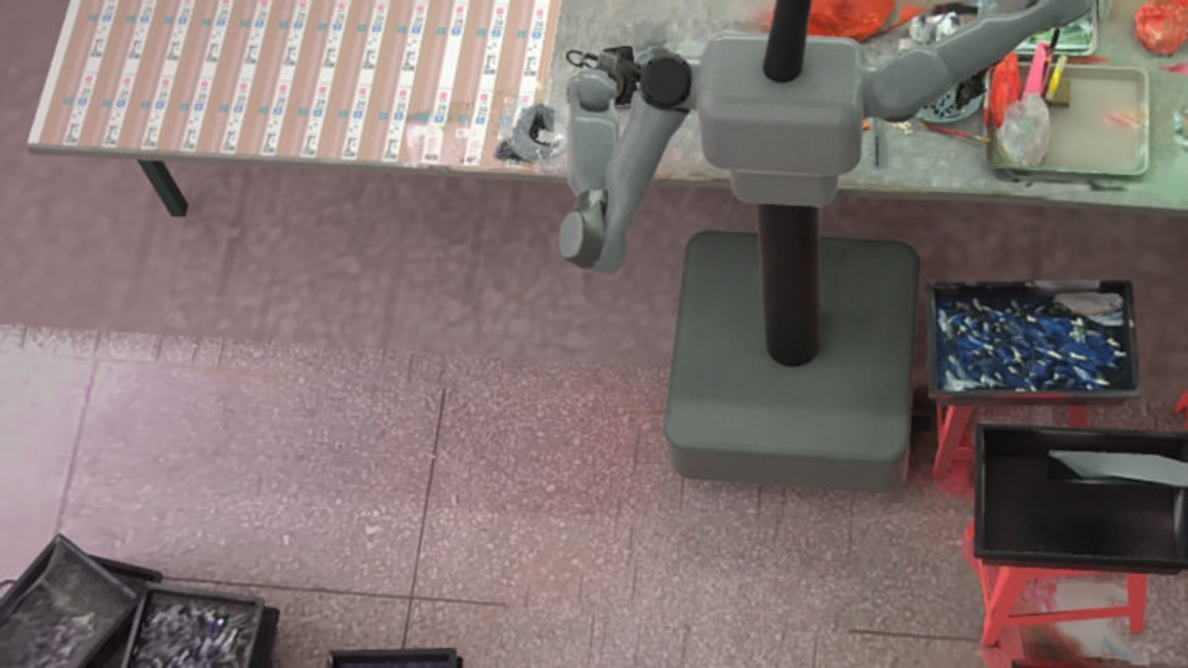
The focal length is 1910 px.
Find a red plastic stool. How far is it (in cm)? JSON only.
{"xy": [949, 444], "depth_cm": 443.4}
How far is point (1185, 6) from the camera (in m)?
4.165
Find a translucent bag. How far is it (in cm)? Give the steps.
Location: (1027, 127)
Endpoints: (1023, 100), (1023, 165)
Size in the image = 165 − 100 = 65 px
Physical size ≈ 14.1 cm
Depth = focal length × physical size / size in the image = 1910 × 14.1 / 65 = 414.3 cm
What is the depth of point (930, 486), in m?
4.588
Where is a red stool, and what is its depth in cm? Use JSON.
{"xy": [1004, 591], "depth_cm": 413.7}
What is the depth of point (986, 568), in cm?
432.3
